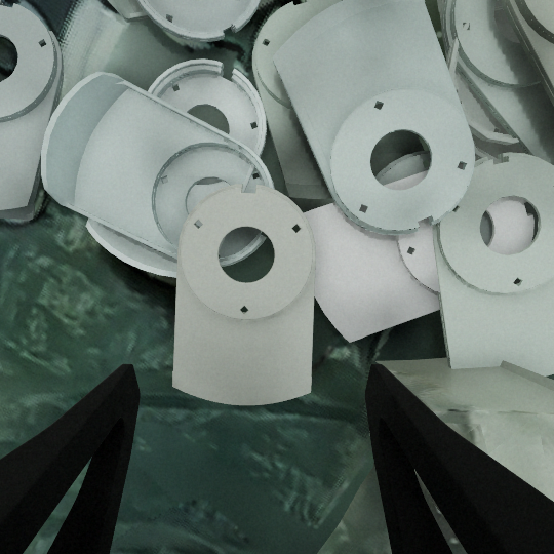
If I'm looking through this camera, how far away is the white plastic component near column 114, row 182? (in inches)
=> 6.8 in.
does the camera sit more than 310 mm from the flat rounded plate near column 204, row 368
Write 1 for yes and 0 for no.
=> 0
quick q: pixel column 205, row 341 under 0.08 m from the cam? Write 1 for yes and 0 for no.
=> 0
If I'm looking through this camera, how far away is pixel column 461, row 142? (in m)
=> 0.154 m.
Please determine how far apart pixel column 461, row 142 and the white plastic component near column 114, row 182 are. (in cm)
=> 13.5 cm.
